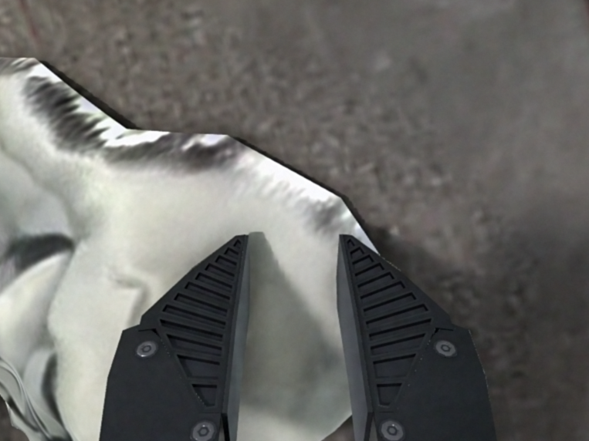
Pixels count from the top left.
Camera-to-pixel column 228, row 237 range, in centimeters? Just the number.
16.6
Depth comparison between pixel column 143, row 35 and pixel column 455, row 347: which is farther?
pixel column 143, row 35
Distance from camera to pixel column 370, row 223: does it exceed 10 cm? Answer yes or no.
yes
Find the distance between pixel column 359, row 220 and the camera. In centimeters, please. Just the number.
19.0
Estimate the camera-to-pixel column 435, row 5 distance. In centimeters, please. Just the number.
17.9
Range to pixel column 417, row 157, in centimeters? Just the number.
18.5
